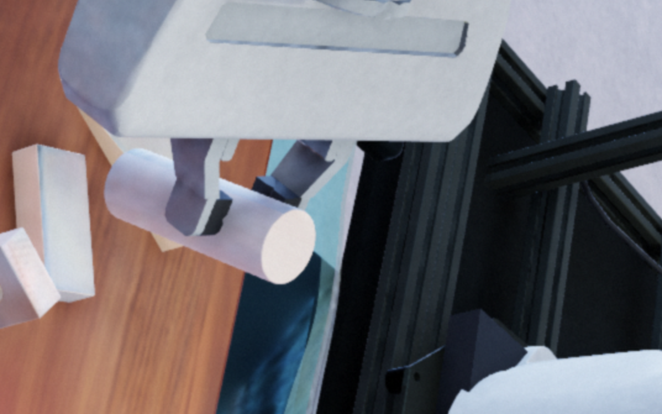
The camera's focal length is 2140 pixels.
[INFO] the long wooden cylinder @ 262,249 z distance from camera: 79.8 centimetres
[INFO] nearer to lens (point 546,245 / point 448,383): point 448,383
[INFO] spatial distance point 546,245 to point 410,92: 41.1 centimetres
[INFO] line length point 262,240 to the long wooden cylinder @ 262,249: 0.3 centimetres
